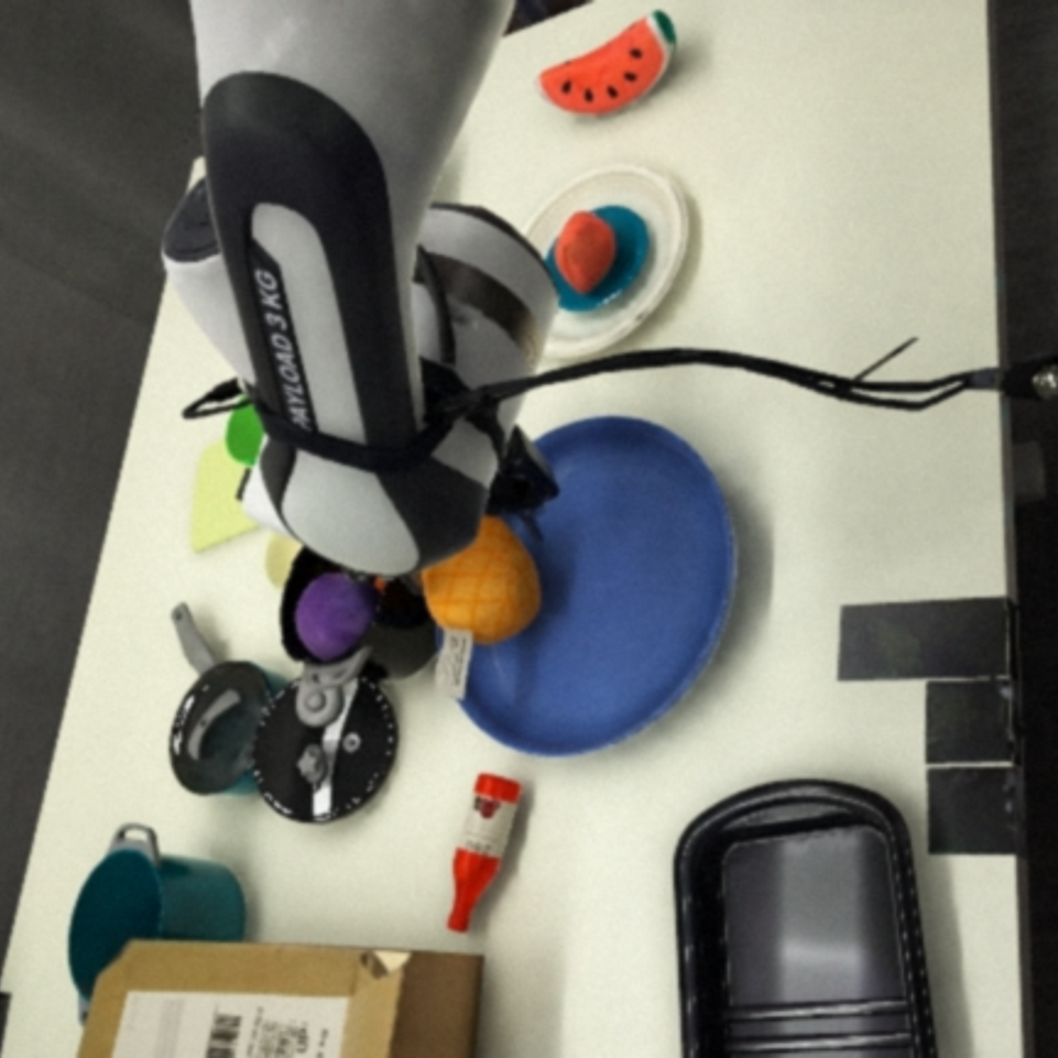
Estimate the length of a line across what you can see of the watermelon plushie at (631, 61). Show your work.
Physical size: about 12.3 cm
Edge pixels: (553, 105), (675, 37)
Size in the image = sqrt((675 - 553)^2 + (105 - 37)^2) = 140 px
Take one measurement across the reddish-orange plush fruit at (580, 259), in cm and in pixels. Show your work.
Physical size: about 5.7 cm
Edge pixels: (569, 283), (601, 218)
Size in the image = sqrt((601 - 569)^2 + (283 - 218)^2) = 72 px
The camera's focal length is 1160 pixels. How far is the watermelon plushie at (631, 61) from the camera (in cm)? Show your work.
Depth = focal length * physical size / size in the image = 1160 * 12.3 / 140 = 101.9 cm
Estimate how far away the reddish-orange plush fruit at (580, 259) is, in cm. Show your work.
Depth = focal length * physical size / size in the image = 1160 * 5.7 / 72 = 91.8 cm
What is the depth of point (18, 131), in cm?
141.2
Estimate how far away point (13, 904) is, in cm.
130.7
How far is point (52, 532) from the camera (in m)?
1.402
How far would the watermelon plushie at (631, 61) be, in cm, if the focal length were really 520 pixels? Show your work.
Depth = focal length * physical size / size in the image = 520 * 12.3 / 140 = 45.7 cm
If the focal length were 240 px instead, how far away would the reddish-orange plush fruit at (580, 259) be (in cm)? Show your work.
Depth = focal length * physical size / size in the image = 240 * 5.7 / 72 = 19.0 cm
